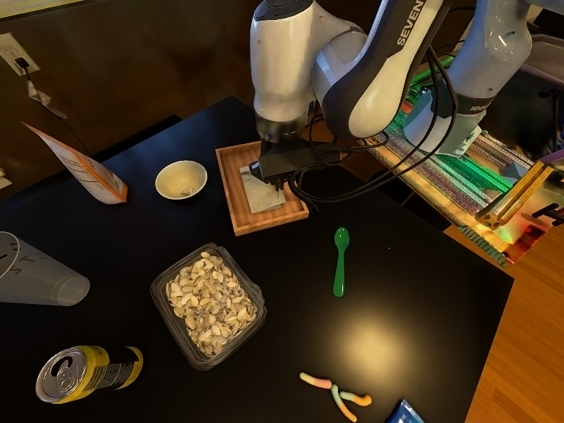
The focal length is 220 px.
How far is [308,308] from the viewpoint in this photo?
446 millimetres

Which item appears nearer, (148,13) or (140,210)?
(140,210)

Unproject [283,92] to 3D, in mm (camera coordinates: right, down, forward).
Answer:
(2, -163, 306)

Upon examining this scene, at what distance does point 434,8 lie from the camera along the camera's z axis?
20.2cm

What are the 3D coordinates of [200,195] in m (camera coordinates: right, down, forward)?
(-0.192, -0.037, 0.527)

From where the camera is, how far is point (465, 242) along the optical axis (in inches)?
53.64

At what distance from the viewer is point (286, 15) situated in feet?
0.803

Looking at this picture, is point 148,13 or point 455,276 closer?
point 455,276

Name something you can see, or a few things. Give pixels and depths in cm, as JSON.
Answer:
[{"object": "wooden tray wall", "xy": [230, 205], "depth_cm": 53.7}, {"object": "drink can", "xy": [56, 386], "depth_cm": 26.1}, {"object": "translucent cup", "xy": [67, 288], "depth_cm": 39.5}, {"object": "clear container", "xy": [206, 364], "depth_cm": 33.0}]

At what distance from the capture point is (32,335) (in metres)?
0.405

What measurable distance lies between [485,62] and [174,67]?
130.2cm

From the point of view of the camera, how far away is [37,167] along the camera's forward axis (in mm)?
1009

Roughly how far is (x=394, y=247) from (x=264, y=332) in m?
0.345

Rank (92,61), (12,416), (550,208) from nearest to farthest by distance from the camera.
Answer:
1. (12,416)
2. (550,208)
3. (92,61)

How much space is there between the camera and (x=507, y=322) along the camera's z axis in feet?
3.721

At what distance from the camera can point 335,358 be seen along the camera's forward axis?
15.88 inches

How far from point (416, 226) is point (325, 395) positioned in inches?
16.35

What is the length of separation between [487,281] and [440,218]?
0.737 metres
